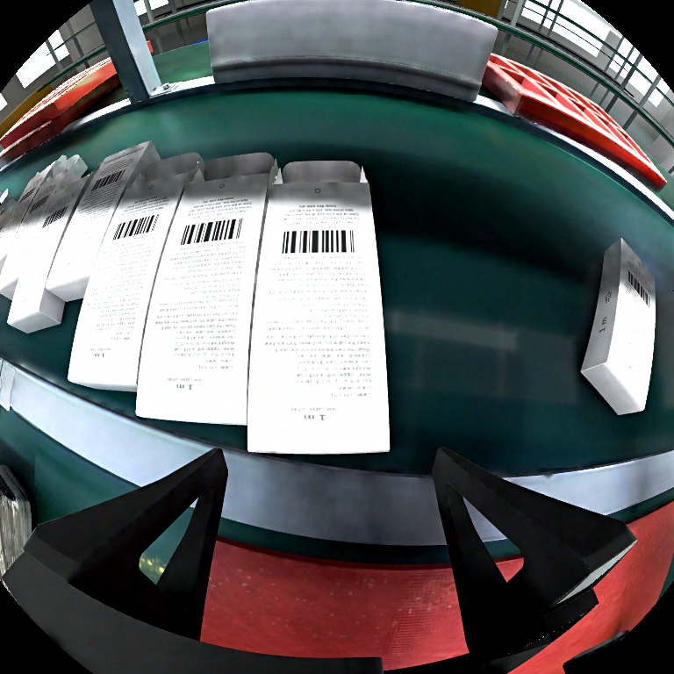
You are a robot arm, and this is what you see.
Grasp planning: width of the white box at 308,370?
Approximately 2.4 inches.
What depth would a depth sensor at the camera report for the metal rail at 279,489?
Approximately 5.0 inches.
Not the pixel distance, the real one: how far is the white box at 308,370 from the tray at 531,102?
Approximately 16.2 inches.
